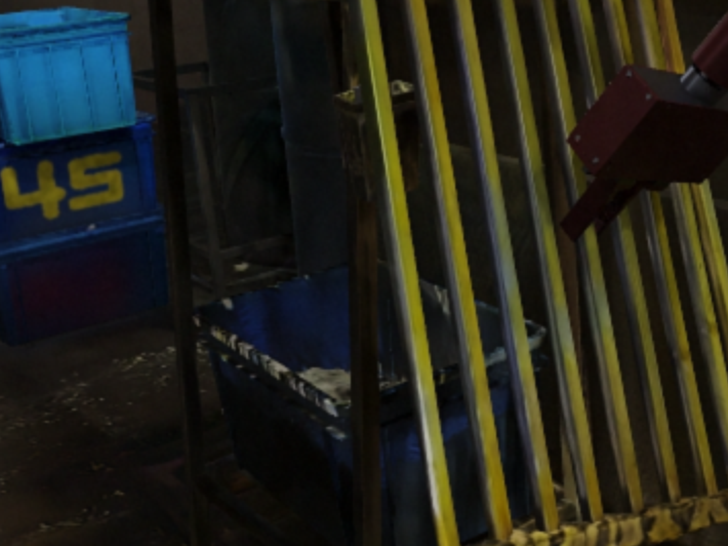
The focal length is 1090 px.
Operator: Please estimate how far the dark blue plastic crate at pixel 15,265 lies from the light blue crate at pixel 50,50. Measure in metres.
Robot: 0.54
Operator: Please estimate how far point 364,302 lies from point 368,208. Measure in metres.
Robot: 0.11
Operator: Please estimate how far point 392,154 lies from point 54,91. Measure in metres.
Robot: 1.92
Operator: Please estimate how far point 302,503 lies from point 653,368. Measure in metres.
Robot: 0.73
